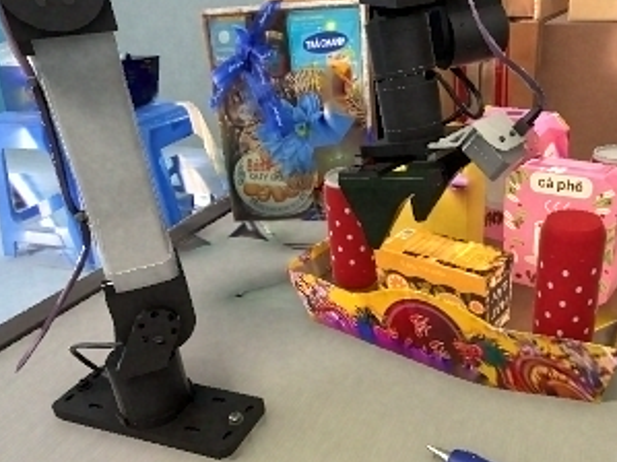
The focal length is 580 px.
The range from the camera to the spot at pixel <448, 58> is 20.6 inches.
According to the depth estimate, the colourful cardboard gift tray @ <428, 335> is 22.1 inches from the camera.
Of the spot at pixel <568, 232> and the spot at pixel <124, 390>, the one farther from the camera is the spot at pixel <124, 390>.
